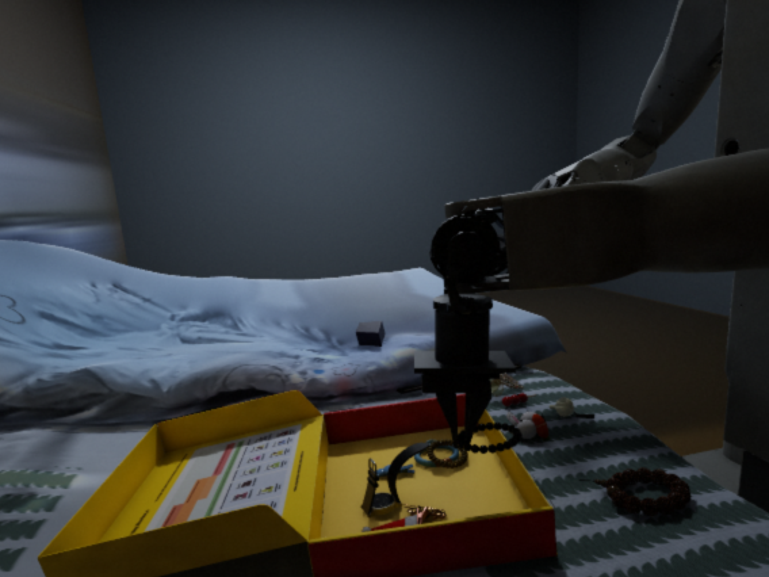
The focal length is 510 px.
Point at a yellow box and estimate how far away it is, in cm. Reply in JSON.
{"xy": [289, 469], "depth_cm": 69.6}
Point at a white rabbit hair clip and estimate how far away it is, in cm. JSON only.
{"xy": [534, 424], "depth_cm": 81.4}
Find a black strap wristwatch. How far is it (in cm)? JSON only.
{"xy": [371, 501], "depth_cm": 64.8}
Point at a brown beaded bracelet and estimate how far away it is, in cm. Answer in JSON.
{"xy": [613, 489], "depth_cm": 64.4}
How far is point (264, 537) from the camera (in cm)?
53.1
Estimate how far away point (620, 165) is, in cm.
111.8
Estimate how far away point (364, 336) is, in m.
1.19
